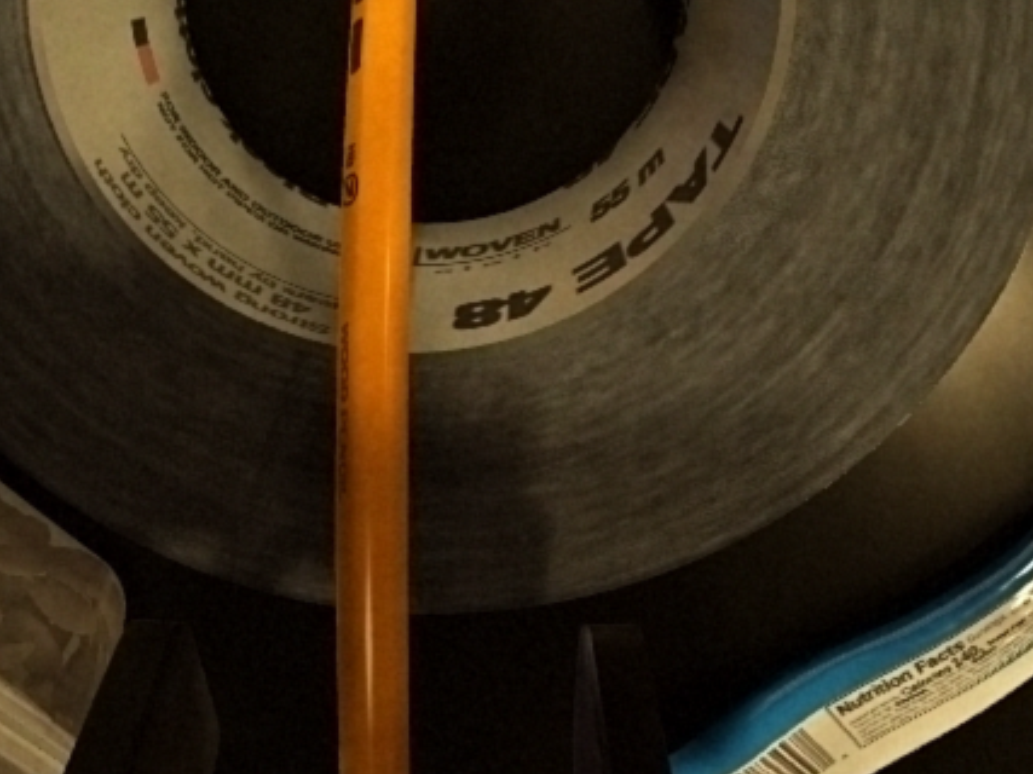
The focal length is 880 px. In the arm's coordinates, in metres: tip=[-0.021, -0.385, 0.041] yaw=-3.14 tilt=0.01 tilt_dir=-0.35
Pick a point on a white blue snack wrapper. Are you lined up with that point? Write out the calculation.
White blue snack wrapper: pixel (966, 651)
Going straight down, the gripper lands at: (397, 594)
Error right in the image ≈ 0.114 m
Error up in the image ≈ -0.047 m
Image right, in the arm's axes = (cos(yaw), sin(yaw)) = (cos(-3.14), sin(-3.14)) = (-1.000, -0.002)
Image up, in the arm's axes = (-sin(yaw), cos(yaw)) = (0.002, -1.000)
Move = error right * image right + error up * image up = 0.114 * (-1.000, -0.002) + (-0.047) * (0.002, -1.000) = (-0.114, 0.047) m
Goal = tip + move = (-0.021, -0.385) + (-0.114, 0.047) = (-0.135, -0.338) m
Length of the move = sqrt((-0.114)^2 + 0.047^2) = 0.123 m
Lined up (within 0.02 m)? 0.123 >= 0.02, so no
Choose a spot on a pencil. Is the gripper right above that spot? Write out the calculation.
Pencil: pixel (366, 189)
Going straight down, the gripper lands at: (397, 594)
Error right in the image ≈ -0.002 m
Error up in the image ≈ 0.054 m
Image right, in the arm's axes = (cos(yaw), sin(yaw)) = (cos(-3.14), sin(-3.14)) = (-1.000, -0.002)
Image up, in the arm's axes = (-sin(yaw), cos(yaw)) = (0.002, -1.000)
Move = error right * image right + error up * image up = -0.002 * (-1.000, -0.002) + 0.054 * (0.002, -1.000) = (0.002, -0.054) m
Goal = tip + move = (-0.021, -0.385) + (0.002, -0.054) = (-0.019, -0.439) m
Length of the move = sqrt(0.002^2 + (-0.054)^2) = 0.054 m
Lined up (within 0.02 m)? 0.054 >= 0.02, so no
